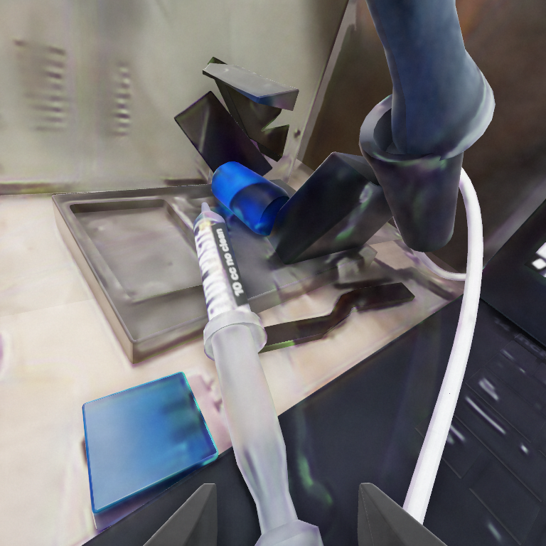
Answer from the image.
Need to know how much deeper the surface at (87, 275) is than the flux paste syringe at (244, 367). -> 1.7 inches
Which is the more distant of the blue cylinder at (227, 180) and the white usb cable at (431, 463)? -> The blue cylinder
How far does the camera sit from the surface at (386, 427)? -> 4.1 inches
